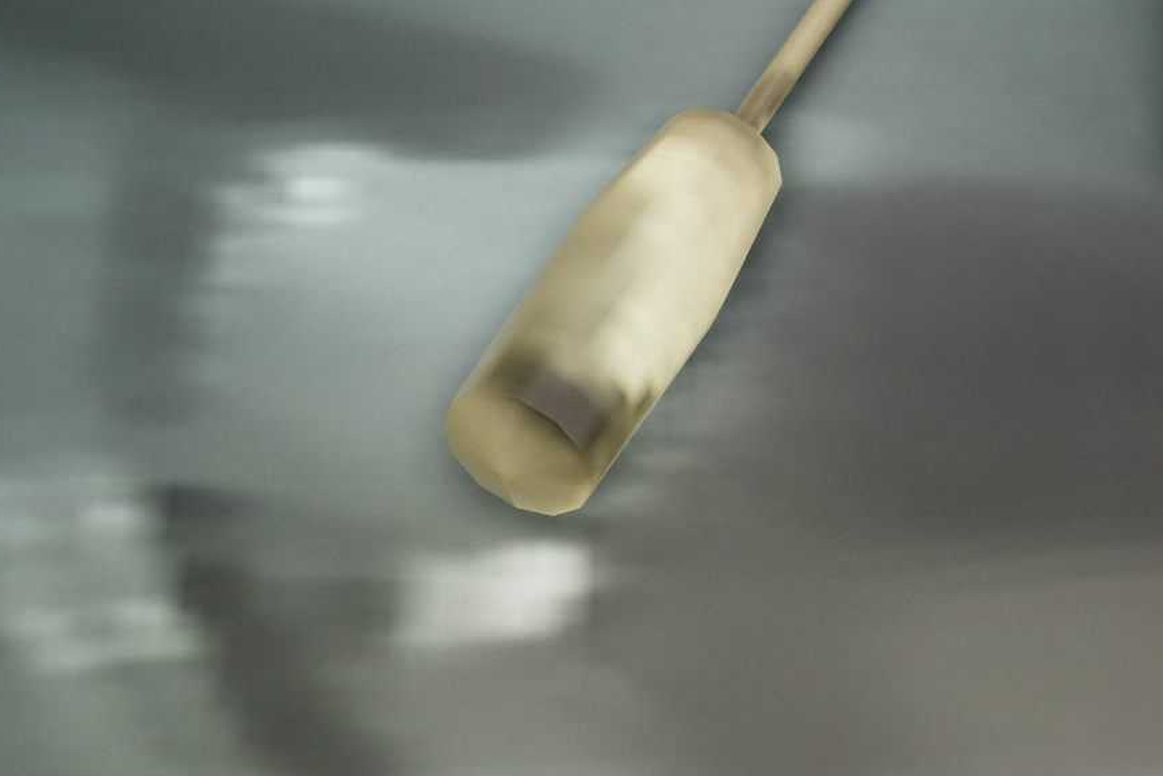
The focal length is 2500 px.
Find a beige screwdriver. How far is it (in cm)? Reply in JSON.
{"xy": [531, 431], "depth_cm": 26.1}
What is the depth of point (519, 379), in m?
0.26
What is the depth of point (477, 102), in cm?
31.5
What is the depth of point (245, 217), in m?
0.30
